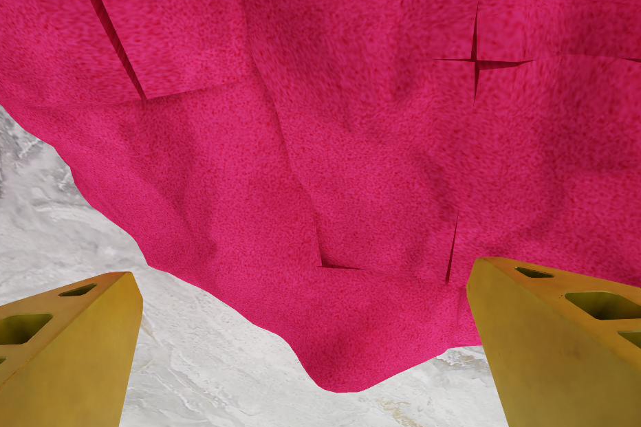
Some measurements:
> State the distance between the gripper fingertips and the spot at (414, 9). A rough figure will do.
about 7 cm
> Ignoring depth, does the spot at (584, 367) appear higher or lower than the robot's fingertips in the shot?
lower
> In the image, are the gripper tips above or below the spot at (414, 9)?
below
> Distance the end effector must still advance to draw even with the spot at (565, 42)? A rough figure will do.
about 2 cm
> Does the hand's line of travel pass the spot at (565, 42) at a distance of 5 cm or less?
no
